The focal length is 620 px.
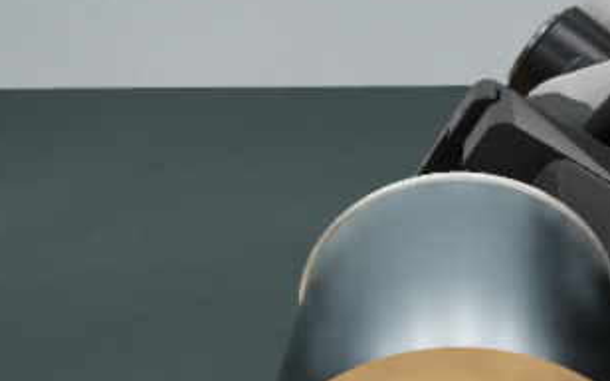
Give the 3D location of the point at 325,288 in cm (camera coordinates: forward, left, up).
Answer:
(12.0, -0.4, -1.9)

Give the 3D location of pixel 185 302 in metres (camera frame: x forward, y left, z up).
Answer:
(1.785, 0.311, -0.308)

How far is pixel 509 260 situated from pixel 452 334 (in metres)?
0.022

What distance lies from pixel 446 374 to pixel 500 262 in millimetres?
28

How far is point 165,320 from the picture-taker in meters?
1.715

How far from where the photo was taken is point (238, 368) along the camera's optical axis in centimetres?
149.1

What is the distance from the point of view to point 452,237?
11.2 cm

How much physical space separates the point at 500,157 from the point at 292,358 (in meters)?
0.092

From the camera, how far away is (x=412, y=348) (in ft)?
0.299

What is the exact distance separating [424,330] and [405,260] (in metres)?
0.019

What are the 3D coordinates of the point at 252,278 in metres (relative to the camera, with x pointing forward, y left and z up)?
(1.862, 0.140, -0.258)

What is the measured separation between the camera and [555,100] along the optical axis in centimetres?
22.3

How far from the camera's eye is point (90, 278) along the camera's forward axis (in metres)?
1.967

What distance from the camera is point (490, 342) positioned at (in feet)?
0.291

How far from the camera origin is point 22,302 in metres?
1.884

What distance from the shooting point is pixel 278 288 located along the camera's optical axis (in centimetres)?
179.5
